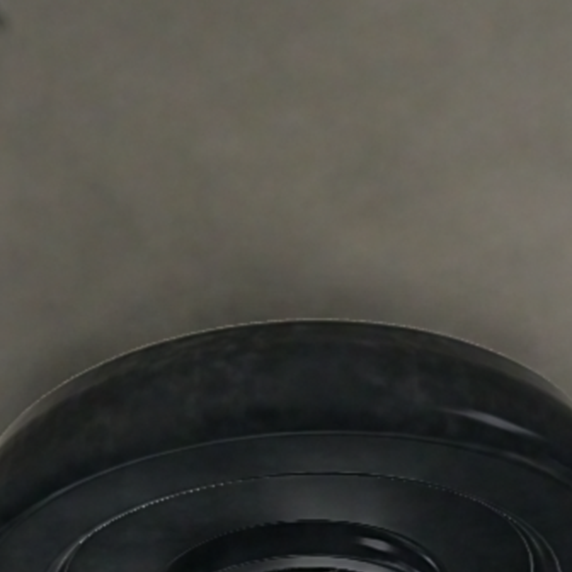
[request] depth from camera for the black plate located at [234, 443]
[reply] approximately 3.3 inches
[request] distance camera the surface at [446, 348]
[reply] approximately 3.6 inches
[request] At what distance from the camera does the surface at [469, 540] appear?
[reply] approximately 4.2 inches
